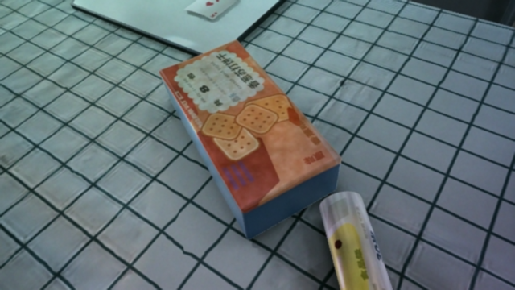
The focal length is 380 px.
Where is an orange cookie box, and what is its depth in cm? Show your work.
Pixel: (229, 107)
Edges: (201, 156), (295, 104)
Size in the image = sqrt((295 - 201)**2 + (156 - 104)**2) = 107 px
Real size ~ 10.1 cm
Depth = focal length * real size / size in the image = 380 * 10.1 / 107 = 35.9 cm
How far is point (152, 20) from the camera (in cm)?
54.5
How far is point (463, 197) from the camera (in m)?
0.337
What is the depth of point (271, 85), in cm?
36.9
